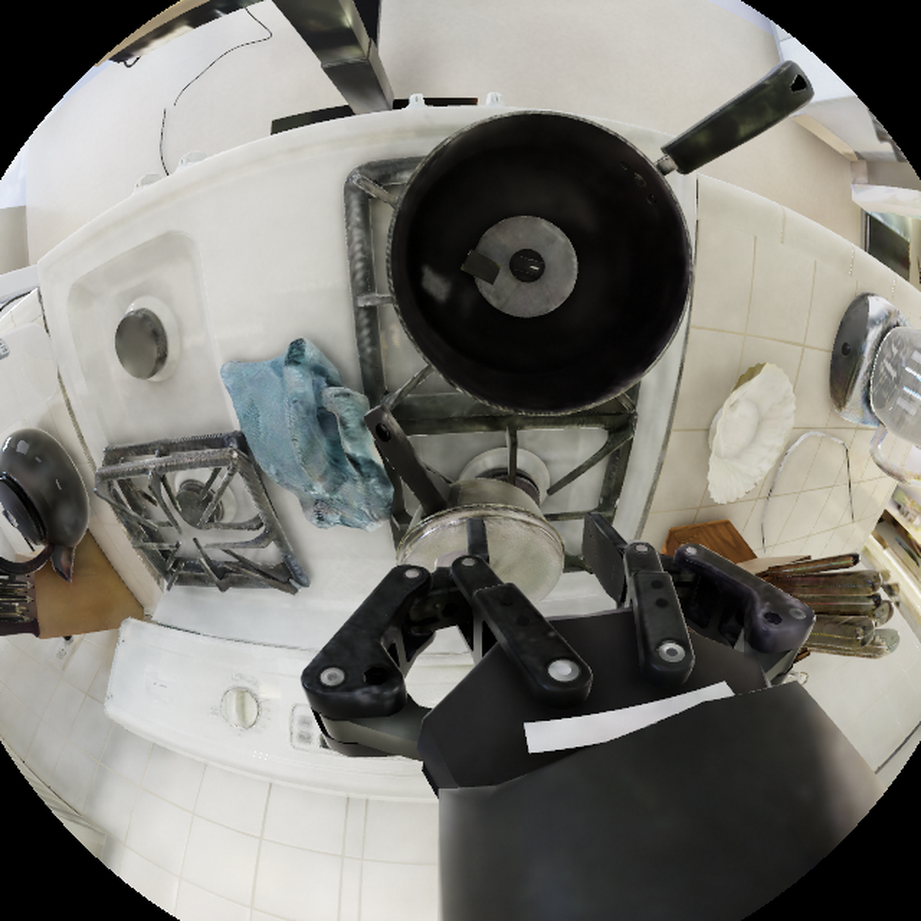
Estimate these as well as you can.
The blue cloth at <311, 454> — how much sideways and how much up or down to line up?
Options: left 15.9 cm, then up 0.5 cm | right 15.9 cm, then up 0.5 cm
left 15.9 cm, then up 0.5 cm
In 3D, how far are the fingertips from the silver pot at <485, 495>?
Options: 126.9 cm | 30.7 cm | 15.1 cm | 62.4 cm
15.1 cm
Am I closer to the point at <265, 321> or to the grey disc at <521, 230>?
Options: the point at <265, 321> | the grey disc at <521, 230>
the grey disc at <521, 230>
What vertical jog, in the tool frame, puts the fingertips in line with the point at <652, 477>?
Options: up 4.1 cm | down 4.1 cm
down 4.1 cm
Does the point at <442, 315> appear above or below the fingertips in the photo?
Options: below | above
above
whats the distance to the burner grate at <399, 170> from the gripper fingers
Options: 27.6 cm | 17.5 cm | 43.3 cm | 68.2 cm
27.6 cm
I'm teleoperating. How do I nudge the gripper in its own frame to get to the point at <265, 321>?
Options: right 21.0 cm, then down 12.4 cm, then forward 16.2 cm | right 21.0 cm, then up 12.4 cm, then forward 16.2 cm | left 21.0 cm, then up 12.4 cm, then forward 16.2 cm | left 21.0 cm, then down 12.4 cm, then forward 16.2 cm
left 21.0 cm, then up 12.4 cm, then forward 16.2 cm
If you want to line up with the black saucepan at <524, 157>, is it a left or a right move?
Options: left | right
right
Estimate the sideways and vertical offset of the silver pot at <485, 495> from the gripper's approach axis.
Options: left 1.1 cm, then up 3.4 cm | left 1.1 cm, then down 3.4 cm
left 1.1 cm, then down 3.4 cm
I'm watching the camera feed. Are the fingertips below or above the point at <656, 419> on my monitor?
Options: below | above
below
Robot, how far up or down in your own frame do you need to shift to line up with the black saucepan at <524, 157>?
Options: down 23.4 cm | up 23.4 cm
up 23.4 cm
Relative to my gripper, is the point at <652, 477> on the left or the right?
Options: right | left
right
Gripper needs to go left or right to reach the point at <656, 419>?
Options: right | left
right
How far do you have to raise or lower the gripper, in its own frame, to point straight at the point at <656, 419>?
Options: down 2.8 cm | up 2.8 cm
up 2.8 cm
